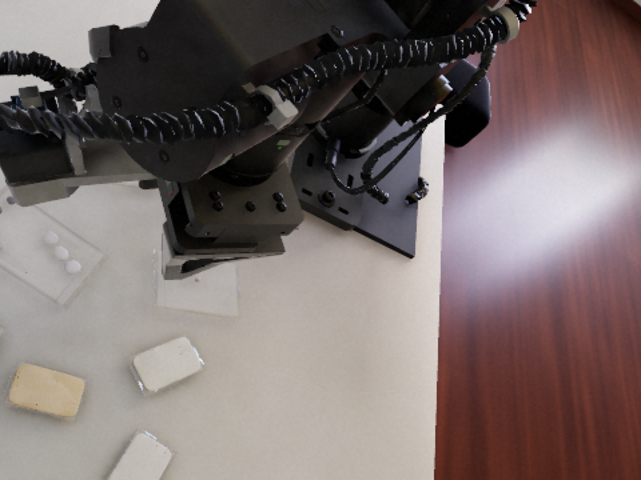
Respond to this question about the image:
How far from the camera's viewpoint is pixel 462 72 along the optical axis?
6.615 feet

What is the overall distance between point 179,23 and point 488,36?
0.357 ft

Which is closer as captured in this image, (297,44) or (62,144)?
(297,44)

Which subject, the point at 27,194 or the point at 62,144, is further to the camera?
the point at 27,194

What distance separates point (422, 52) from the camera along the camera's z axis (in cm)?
24.4

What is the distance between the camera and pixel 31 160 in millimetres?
316

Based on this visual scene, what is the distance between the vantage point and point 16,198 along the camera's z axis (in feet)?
1.11

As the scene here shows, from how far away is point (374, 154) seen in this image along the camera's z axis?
55.2 centimetres

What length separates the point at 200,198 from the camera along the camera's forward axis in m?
0.35

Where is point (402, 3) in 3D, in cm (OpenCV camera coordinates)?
(3.1, -8.8, 25.8)

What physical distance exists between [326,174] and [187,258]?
239 mm

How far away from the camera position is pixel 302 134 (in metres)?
0.34

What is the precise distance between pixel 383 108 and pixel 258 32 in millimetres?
349

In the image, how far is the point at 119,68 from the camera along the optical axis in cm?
24.9

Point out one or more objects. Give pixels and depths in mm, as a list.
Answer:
- small white block (160, 372): 432 mm
- small tan block (68, 395): 396 mm

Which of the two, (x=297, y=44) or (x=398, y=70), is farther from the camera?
(x=398, y=70)

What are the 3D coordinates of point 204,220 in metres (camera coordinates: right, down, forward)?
(-0.056, -0.009, 0.340)

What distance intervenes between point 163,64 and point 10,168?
120mm
